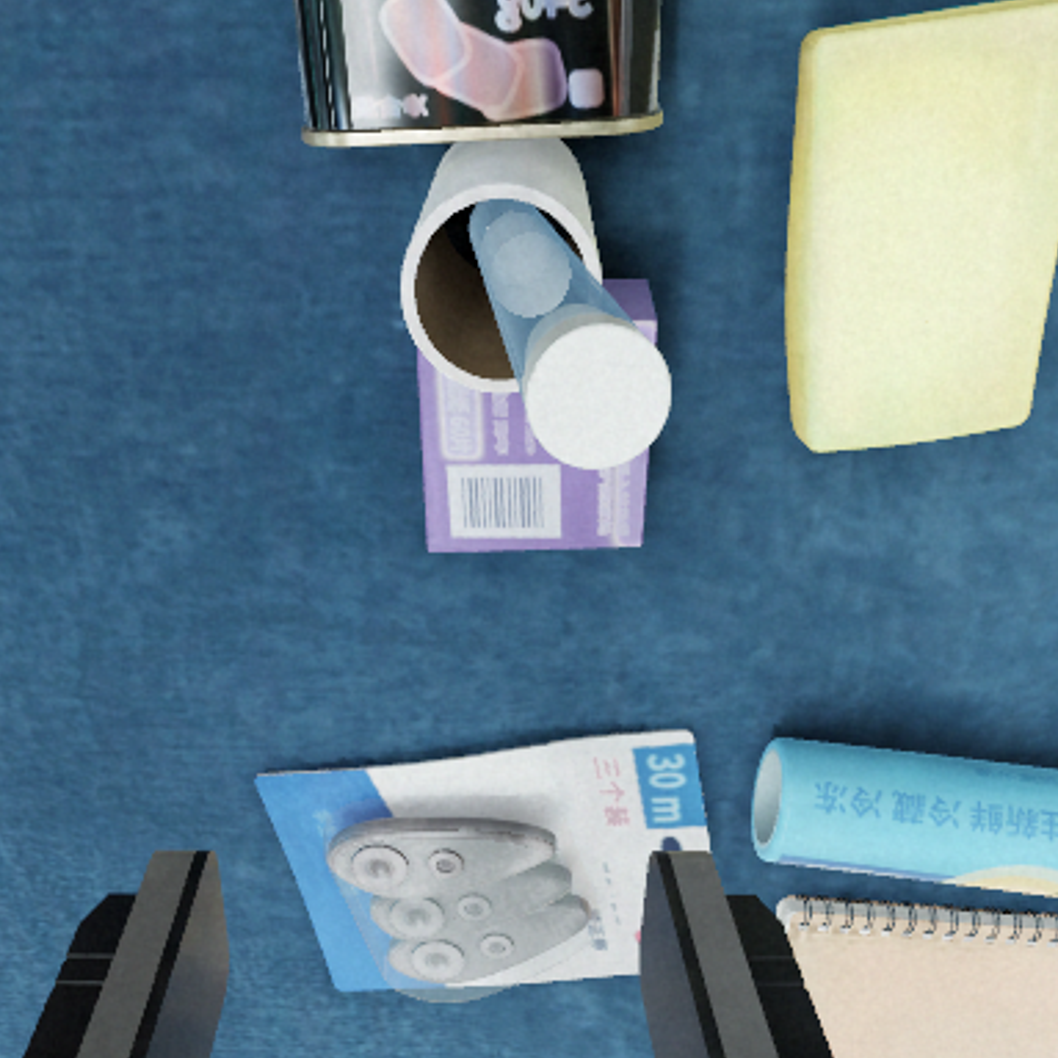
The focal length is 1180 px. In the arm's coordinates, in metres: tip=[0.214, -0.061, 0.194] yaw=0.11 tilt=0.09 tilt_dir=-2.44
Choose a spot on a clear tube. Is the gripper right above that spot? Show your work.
Clear tube: at (529, 294)
Spot straight below the gripper: (503, 362)
Gap right in the image ≈ 0.008 m
Gap up in the image ≈ 0.050 m
Image right, in the arm's axes = (cos(yaw), sin(yaw)) = (cos(0.11), sin(0.11)) = (0.994, 0.110)
Image up, in the arm's axes = (-sin(yaw), cos(yaw)) = (-0.110, 0.994)
Move = gap right × image right + gap up × image up = 0.008 × (0.994, 0.110) + 0.050 × (-0.110, 0.994) = (0.002, 0.051) m
Target = tip + move = (0.214, -0.061) + (0.002, 0.051) = (0.216, -0.010) m
Length of the move = √(0.002² + 0.051²) = 0.051 m
Lined up (within 0.02 m)? 0.051 ≥ 0.02, so no
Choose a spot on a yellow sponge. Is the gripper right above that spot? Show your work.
Yellow sponge: at (951, 291)
Spot straight below the gripper: (503, 362)
Gap right in the image ≈ 0.121 m
Gap up in the image ≈ 0.019 m
Image right, in the arm's axes = (cos(yaw), sin(yaw)) = (cos(0.11), sin(0.11)) = (0.994, 0.110)
Image up, in the arm's axes = (-sin(yaw), cos(yaw)) = (-0.110, 0.994)
Move = gap right × image right + gap up × image up = 0.121 × (0.994, 0.110) + 0.019 × (-0.110, 0.994) = (0.118, 0.032) m
Target = tip + move = (0.214, -0.061) + (0.118, 0.032) = (0.332, -0.029) m
Length of the move = √(0.118² + 0.032²) = 0.122 m
Lined up (within 0.02 m)? 0.122 ≥ 0.02, so no
